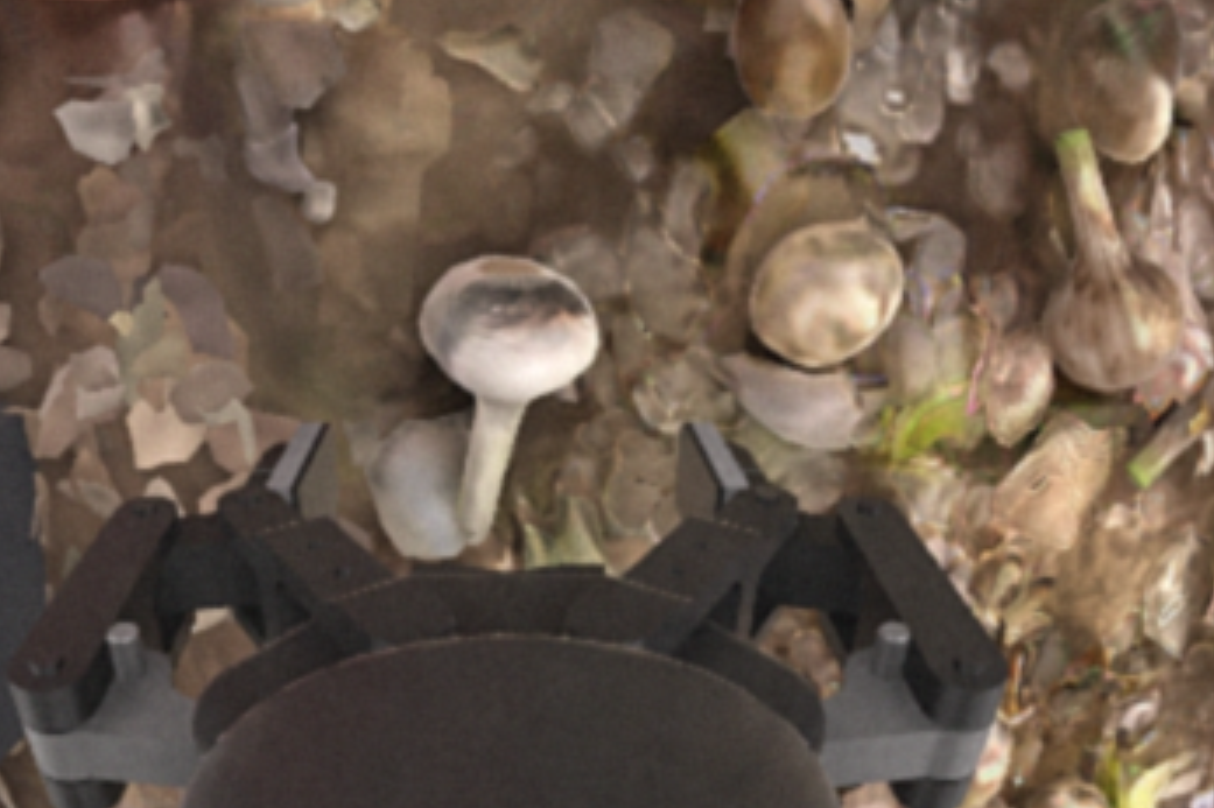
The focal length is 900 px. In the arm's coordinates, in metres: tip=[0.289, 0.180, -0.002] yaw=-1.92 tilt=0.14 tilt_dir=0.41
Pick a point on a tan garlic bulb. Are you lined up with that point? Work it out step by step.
Tan garlic bulb: at (1107, 292)
Where the gripper would land: (525, 393)
Offset right in the image ≈ 0.186 m
Offset up in the image ≈ 0.032 m
Image right, in the arm's axes = (cos(yaw), sin(yaw)) = (cos(-1.92), sin(-1.92)) = (-0.342, -0.940)
Image up, in the arm's axes = (-sin(yaw), cos(yaw)) = (0.940, -0.342)
Move = offset right × image right + offset up × image up = 0.186 × (-0.342, -0.940) + 0.032 × (0.940, -0.342) = (-0.034, -0.186) m
New position = tip + move = (0.289, 0.180) + (-0.034, -0.186) = (0.255, -0.006) m
Distance to move = √((-0.034)² + (-0.186)²) = 0.189 m
Lined up (within 0.02 m)? 0.189 ≥ 0.02, so no
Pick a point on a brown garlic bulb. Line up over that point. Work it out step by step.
Brown garlic bulb: at (778, 68)
Where the gripper would land: (525, 393)
Offset right in the image ≈ 0.071 m
Offset up in the image ≈ 0.094 m
Image right, in the arm's axes = (cos(yaw), sin(yaw)) = (cos(-1.92), sin(-1.92)) = (-0.342, -0.940)
Image up, in the arm's axes = (-sin(yaw), cos(yaw)) = (0.940, -0.342)
Move = offset right × image right + offset up × image up = 0.071 × (-0.342, -0.940) + 0.094 × (0.940, -0.342) = (0.064, -0.099) m
New position = tip + move = (0.289, 0.180) + (0.064, -0.099) = (0.353, 0.081) m
Distance to move = √(0.064² + (-0.099)²) = 0.118 m
Lined up before the move (within 0.02 m)? 0.118 ≥ 0.02, so no
